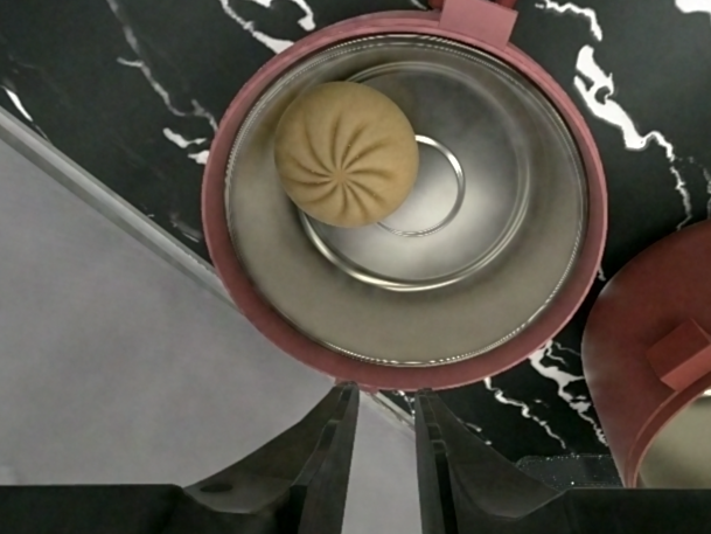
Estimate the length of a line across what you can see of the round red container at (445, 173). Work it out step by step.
Actual span ≈ 13.4 cm
Endpoints: (313, 32), (574, 311)
Apparent span = √((574 − 313)² + (311 − 32)²) = 382 px
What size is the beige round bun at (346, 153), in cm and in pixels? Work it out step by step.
Actual span ≈ 5.7 cm
Endpoints: (346, 81), (346, 227)
Apparent span = 227 − 81 = 146 px
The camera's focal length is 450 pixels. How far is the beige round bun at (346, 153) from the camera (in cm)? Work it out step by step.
Distance = focal length × actual span / apparent span = 450 × 5.7 / 146 = 17.6 cm
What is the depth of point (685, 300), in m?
0.177
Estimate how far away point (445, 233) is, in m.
0.225
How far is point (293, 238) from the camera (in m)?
0.220
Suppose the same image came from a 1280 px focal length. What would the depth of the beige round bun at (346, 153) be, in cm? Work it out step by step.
Distance = focal length × actual span / apparent span = 1280 × 5.7 / 146 = 50.0 cm
